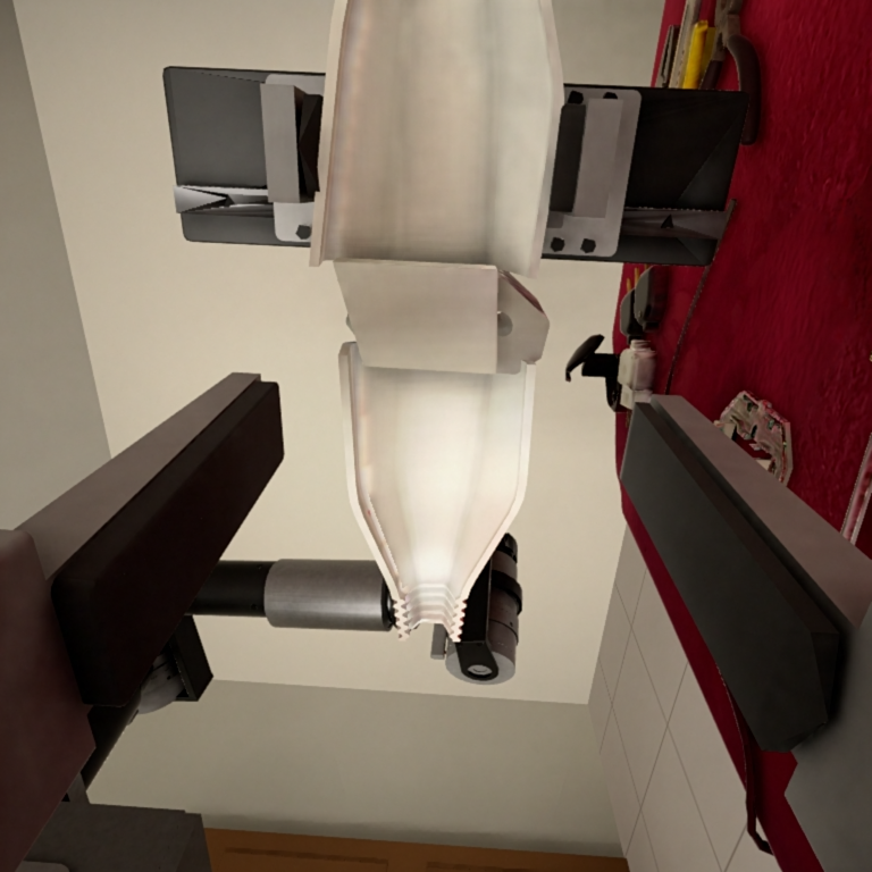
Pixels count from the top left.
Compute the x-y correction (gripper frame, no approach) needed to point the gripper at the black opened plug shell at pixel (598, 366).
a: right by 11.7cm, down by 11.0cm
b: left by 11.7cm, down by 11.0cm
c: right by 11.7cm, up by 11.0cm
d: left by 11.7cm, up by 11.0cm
a
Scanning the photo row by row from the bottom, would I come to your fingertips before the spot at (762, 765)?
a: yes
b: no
b
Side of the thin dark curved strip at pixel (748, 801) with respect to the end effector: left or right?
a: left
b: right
b
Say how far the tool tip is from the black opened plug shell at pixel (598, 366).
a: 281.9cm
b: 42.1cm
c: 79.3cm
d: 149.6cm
b
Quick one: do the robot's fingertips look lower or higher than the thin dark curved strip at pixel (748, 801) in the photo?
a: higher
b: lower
a
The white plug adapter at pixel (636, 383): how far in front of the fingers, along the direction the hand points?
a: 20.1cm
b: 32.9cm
b
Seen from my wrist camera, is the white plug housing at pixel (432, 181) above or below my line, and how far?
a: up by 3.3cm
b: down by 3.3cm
a
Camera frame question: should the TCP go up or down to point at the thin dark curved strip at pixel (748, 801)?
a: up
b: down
b
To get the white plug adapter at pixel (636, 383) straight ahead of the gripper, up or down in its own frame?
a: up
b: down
b
